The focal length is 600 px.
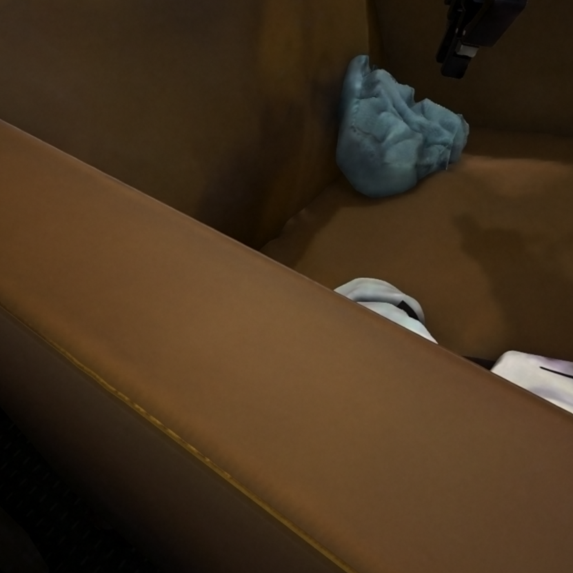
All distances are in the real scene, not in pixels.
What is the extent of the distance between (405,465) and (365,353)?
49 millimetres

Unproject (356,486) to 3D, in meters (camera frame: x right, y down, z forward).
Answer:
(0.023, 0.065, 0.199)

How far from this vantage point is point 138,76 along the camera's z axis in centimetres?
46.4

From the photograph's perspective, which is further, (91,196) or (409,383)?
(91,196)

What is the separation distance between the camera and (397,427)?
214 millimetres

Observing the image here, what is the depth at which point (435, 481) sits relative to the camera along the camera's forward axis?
0.199 m

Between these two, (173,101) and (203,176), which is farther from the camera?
(203,176)

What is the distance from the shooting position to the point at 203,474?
21.6 centimetres

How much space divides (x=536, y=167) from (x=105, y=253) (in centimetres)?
52.6

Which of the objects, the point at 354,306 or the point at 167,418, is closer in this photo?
the point at 167,418

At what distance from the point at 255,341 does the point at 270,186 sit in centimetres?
37.9

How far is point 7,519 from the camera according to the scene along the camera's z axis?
805 mm

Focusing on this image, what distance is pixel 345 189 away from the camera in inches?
27.43

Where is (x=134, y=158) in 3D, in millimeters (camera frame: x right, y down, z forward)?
(-121, -103, 471)

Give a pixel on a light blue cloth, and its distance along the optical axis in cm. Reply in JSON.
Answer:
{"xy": [372, 105], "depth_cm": 64.9}

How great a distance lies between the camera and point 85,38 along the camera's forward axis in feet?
1.426

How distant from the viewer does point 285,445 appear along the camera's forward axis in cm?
21.0

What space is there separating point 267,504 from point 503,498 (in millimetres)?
76
